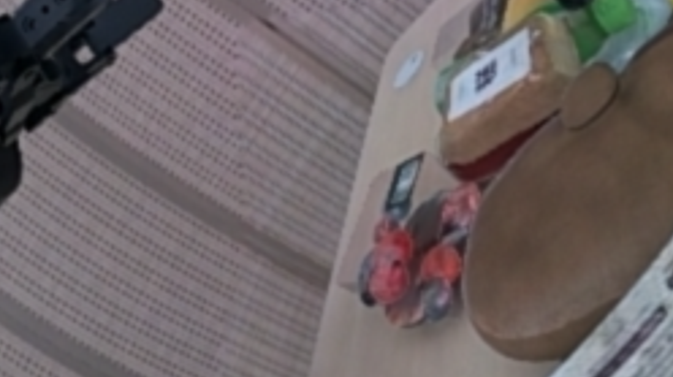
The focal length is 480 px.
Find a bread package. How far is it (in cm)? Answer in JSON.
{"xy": [530, 52], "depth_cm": 28.7}
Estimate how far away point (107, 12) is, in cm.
22.5
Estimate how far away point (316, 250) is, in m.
1.258
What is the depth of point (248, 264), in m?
1.186
